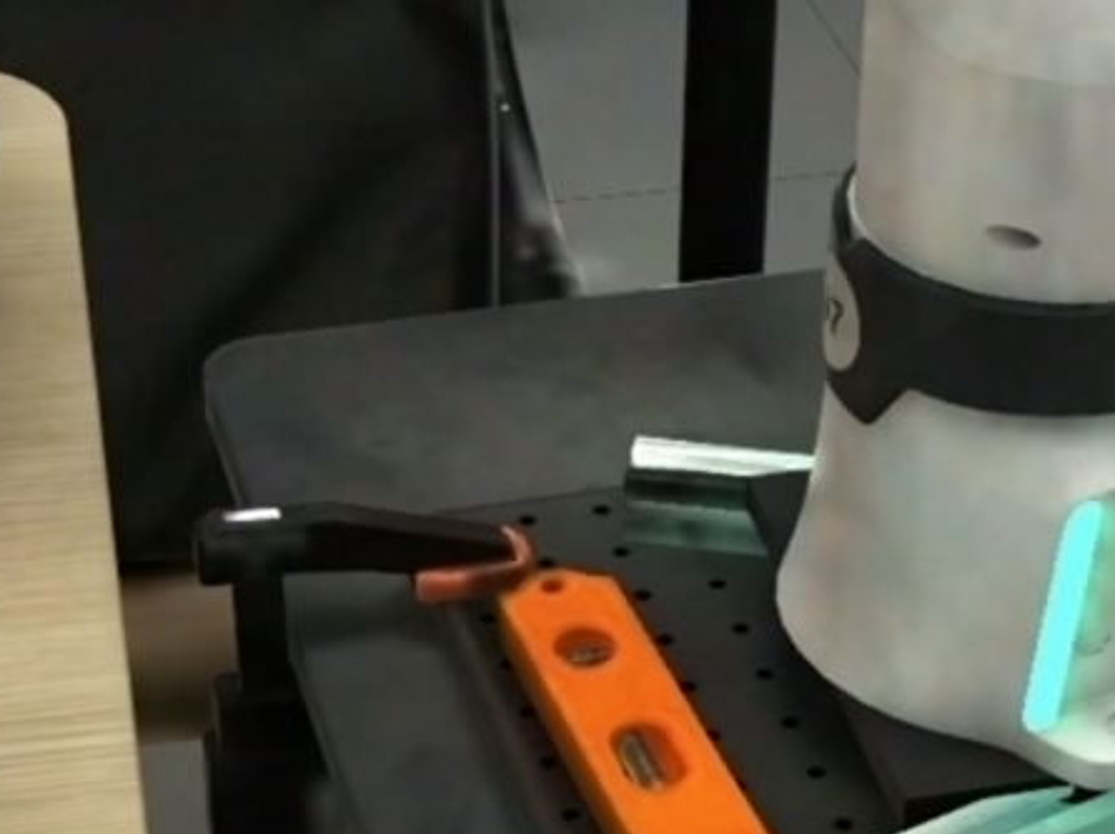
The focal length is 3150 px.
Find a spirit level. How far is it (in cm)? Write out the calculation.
Position in the image: (600, 684)
Edge pixels: (601, 828), (721, 759)
Size in pixels = sqrt((721 - 601)^2 + (828 - 759)^2) = 138 px
True size: about 4.0 cm
Distance from the camera = focal length * true size / size in pixels = 3150 * 4.0 / 138 = 91.3 cm
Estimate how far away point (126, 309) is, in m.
1.387
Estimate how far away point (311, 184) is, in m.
1.422
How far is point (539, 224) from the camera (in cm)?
163.1
